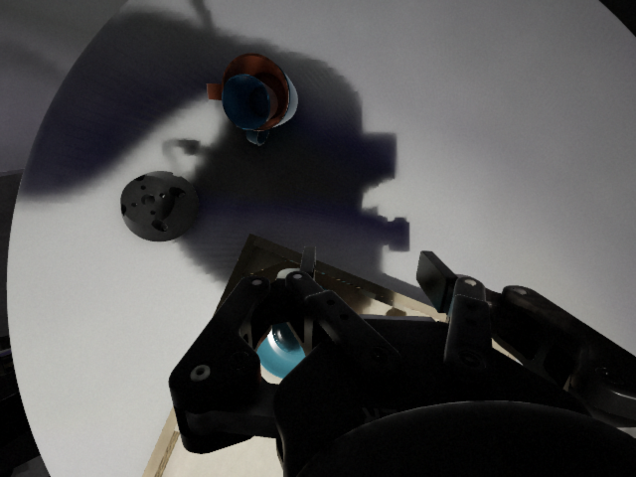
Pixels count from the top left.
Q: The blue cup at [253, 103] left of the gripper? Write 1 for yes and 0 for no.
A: 1
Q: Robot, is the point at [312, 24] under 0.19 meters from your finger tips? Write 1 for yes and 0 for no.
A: 0
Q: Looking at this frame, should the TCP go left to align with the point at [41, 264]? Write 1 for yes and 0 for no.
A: 1
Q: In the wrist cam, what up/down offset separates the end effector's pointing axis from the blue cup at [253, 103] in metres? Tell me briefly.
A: It's 0.108 meters up.
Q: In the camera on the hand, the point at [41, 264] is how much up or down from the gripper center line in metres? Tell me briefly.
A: Around 0.036 meters down, I think.
